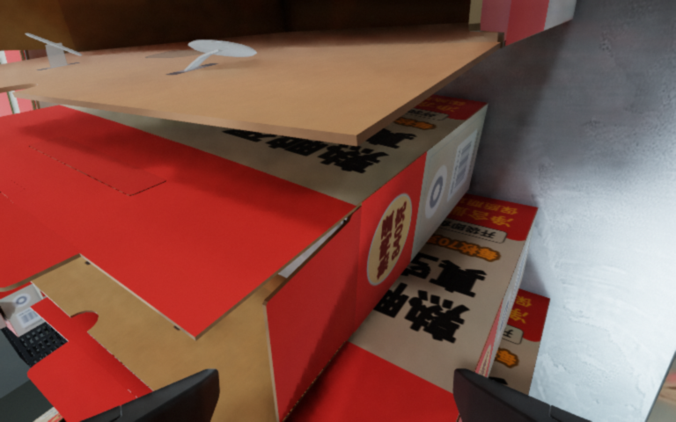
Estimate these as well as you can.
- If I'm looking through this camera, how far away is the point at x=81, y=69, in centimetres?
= 15.3
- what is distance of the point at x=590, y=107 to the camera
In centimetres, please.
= 28.1
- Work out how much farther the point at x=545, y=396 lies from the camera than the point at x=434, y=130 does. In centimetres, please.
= 16.8
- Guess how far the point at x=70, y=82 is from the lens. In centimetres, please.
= 12.2
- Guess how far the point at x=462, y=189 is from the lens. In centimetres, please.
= 33.9
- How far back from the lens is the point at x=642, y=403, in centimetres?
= 35.7
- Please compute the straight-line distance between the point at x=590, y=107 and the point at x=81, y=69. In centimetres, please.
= 33.0
